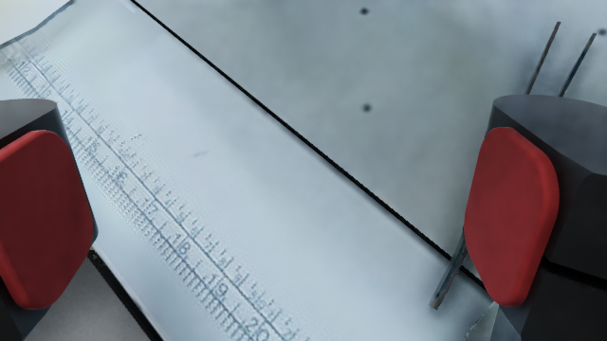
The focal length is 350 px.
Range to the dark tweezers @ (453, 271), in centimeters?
12.7 cm
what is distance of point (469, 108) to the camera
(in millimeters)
152 mm
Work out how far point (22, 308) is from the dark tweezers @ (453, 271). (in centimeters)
12.4 cm
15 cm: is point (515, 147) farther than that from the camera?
No
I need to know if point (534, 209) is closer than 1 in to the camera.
No
